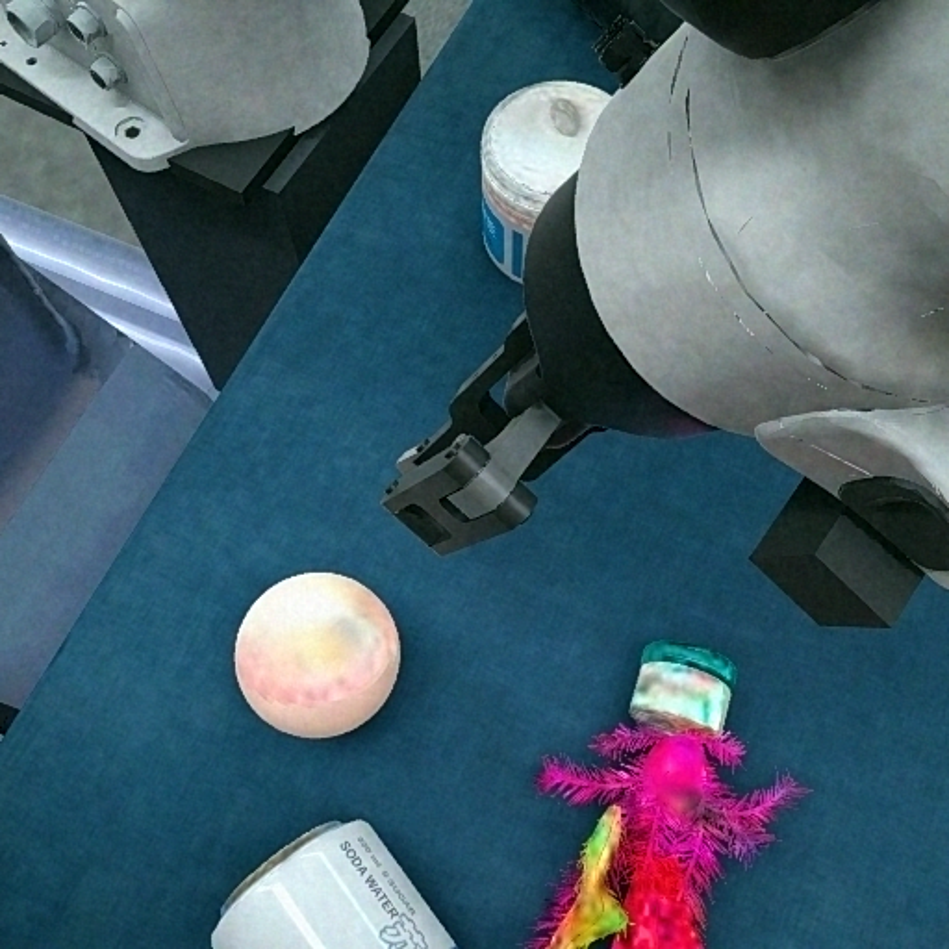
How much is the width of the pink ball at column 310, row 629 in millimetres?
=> 61
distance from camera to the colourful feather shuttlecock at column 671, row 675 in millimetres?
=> 397
